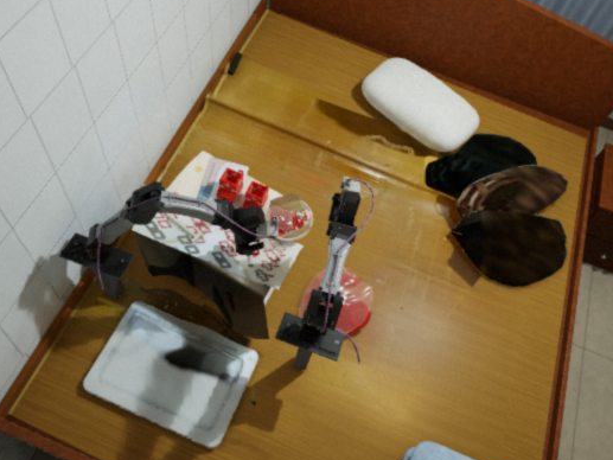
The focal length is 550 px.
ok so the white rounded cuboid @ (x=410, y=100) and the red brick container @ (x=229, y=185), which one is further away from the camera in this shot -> white rounded cuboid
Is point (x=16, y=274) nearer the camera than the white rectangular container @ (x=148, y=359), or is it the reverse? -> point (x=16, y=274)
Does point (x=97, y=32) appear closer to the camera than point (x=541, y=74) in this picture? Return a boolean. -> True
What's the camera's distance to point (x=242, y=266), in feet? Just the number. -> 6.7
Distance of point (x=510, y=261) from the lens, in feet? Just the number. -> 8.1
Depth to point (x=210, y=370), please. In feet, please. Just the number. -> 7.1
